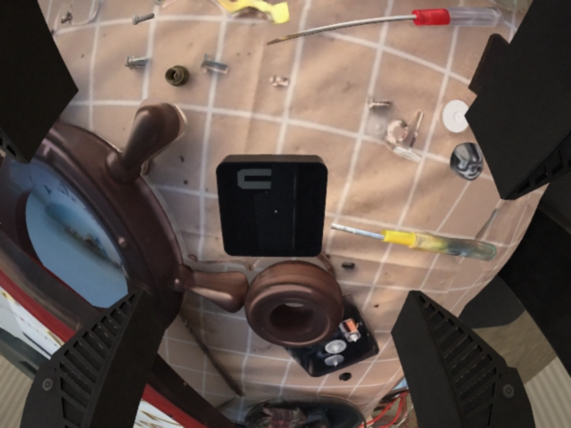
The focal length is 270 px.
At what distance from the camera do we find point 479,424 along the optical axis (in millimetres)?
45

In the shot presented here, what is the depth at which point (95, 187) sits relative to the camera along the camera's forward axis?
12.2 cm

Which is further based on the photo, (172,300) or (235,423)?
(235,423)

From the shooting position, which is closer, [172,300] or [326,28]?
[326,28]

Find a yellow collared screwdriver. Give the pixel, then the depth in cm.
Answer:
(432, 241), 15.4 cm

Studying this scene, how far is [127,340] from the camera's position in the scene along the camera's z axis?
7.3 cm

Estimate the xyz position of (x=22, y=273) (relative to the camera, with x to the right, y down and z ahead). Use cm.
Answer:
(-14.7, 3.3, 10.0)

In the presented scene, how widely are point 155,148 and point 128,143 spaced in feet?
0.050

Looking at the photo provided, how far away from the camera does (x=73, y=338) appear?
0.218 feet

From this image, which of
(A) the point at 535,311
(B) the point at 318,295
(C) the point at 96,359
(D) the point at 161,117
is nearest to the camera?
(C) the point at 96,359

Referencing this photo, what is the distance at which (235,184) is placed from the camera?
15.1cm

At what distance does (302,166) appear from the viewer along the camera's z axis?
0.146 m

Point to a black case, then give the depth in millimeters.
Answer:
[309, 226], 163 millimeters

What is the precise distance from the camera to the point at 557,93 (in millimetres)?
28

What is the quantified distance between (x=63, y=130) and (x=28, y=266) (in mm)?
81

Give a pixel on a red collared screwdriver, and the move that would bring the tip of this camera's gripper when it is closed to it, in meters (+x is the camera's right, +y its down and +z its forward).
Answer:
[467,12], offset (0.097, -0.133, -0.024)

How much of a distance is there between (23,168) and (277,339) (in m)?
0.200

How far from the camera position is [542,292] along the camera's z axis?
0.916 feet

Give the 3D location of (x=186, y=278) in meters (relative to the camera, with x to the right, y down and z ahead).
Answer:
(-0.059, 0.039, 0.153)

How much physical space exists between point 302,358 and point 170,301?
112mm
